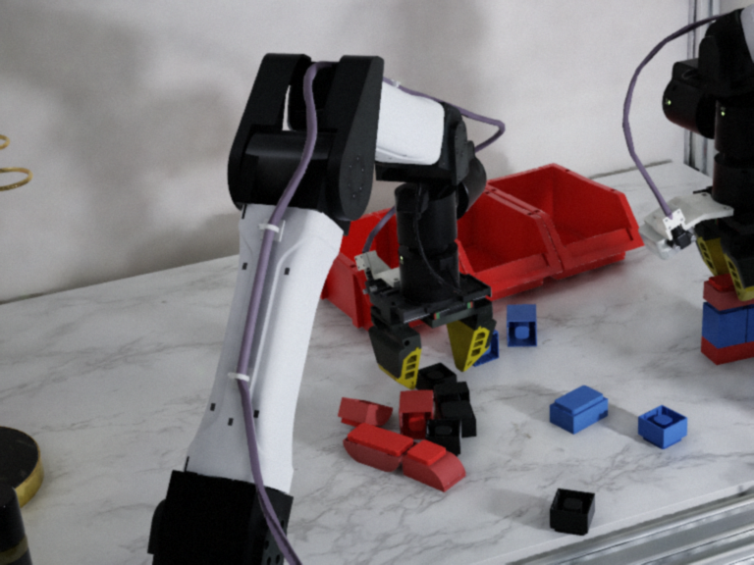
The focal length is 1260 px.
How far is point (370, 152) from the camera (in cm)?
92.6
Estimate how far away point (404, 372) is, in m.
1.210
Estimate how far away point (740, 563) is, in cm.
100.5
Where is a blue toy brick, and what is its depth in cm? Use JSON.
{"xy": [522, 317], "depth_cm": 133.2}
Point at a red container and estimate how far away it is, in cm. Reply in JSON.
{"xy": [592, 215], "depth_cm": 155.3}
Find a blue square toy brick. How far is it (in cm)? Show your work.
Location: (667, 428)
Edges: (639, 415), (682, 437)
Size in the image = √((682 - 639)² + (437 - 415)²) = 48 px
Actual size ≈ 4.3 cm
Depth = focal length × actual size / size in the image = 1260 × 4.3 / 48 = 112.9 cm
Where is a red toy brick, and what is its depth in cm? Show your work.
Location: (446, 464)
Edges: (407, 454), (463, 478)
Size in the image = √((463 - 407)² + (478 - 454)²) = 61 px
Actual size ≈ 5.4 cm
Depth = focal length × actual size / size in the image = 1260 × 5.4 / 61 = 111.5 cm
